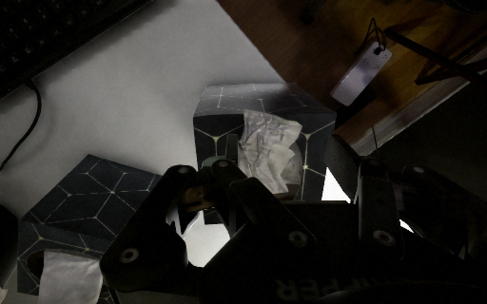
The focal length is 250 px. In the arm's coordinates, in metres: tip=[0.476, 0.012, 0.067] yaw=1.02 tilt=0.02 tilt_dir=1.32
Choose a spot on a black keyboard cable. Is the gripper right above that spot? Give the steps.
Black keyboard cable: pixel (22, 140)
Spot straight below the gripper: (274, 128)
Offset right in the image ≈ -0.289 m
Offset up in the image ≈ -0.054 m
Image right, in the arm's axes = (cos(yaw), sin(yaw)) = (cos(1.02), sin(1.02)) = (0.523, 0.852)
Image up, in the arm's axes = (-sin(yaw), cos(yaw)) = (-0.852, 0.523)
Move = offset right × image right + offset up × image up = -0.289 × (0.523, 0.852) + (-0.054) × (-0.852, 0.523) = (-0.105, -0.274) m
Target = tip + move = (0.476, 0.012) + (-0.105, -0.274) = (0.371, -0.262) m
Length of the move = √((-0.105)² + (-0.274)²) = 0.293 m
Lined up (within 0.02 m)? 0.293 ≥ 0.02, so no
